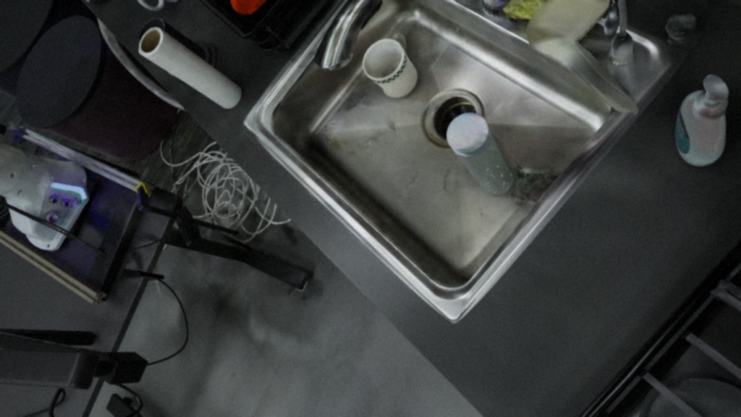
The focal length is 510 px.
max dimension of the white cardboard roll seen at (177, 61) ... 205 mm
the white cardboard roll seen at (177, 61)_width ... 51 mm
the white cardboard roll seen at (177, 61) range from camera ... 852 mm
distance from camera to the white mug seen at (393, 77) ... 912 mm
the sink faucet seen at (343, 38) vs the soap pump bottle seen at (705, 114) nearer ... the soap pump bottle
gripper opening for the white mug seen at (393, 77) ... 86 mm
